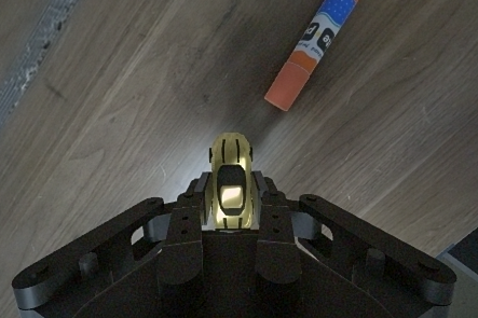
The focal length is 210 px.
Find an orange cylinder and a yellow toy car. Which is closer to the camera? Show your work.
Orange cylinder: at (297, 75), depth ≈ 17.6 cm
Yellow toy car: at (228, 175), depth ≈ 14.4 cm
Depths: 14.4 < 17.6
Closer to the camera: yellow toy car
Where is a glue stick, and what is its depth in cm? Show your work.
Position in the image: (322, 22)
Edge pixels: (315, 15), (338, 30)
Span in pixels = sqrt((338 - 315)^2 + (30 - 15)^2) = 27 px
True span ≈ 2.3 cm
Depth = focal length * true span / span in pixels = 210 * 2.3 / 27 = 17.9 cm
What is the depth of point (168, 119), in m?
0.21
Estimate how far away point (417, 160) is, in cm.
21.6
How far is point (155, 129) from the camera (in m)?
0.21
